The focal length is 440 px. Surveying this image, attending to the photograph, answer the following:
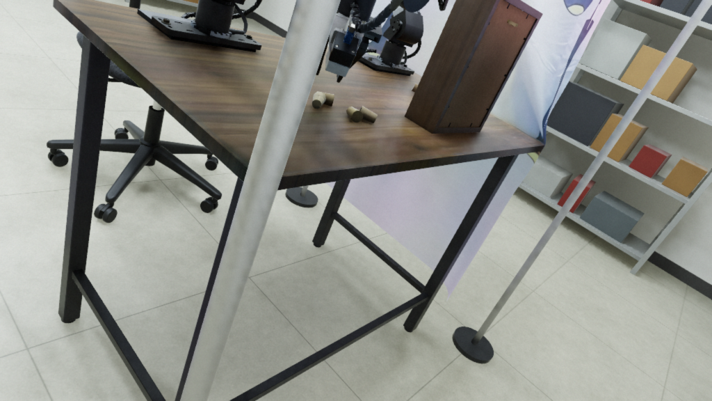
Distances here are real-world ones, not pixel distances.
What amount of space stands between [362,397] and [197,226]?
811mm

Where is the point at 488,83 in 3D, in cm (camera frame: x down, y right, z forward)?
(-24.2, 27.5, 92.5)

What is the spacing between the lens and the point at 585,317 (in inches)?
80.14

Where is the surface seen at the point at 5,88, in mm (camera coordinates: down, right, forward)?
(-476, -1487, 1886)

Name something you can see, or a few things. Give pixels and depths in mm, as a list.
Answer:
- brown wooden box (463, 70): 810 mm

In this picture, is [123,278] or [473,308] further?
[473,308]

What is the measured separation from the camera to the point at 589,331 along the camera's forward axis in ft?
6.380

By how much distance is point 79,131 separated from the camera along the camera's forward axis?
2.766ft

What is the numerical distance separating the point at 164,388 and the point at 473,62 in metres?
0.971

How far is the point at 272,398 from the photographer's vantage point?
110.0 cm

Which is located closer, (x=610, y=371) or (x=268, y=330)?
(x=268, y=330)

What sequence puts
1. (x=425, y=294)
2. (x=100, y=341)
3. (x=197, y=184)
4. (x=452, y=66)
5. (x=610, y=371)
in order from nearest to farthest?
(x=452, y=66) < (x=100, y=341) < (x=425, y=294) < (x=197, y=184) < (x=610, y=371)

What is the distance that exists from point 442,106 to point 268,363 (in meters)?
0.805

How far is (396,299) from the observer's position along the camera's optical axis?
163.3 centimetres

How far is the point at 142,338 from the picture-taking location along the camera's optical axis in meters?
1.109

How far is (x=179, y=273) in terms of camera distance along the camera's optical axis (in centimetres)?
134.5

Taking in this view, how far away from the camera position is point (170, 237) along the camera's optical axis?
146.6 cm

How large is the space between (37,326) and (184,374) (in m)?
0.578
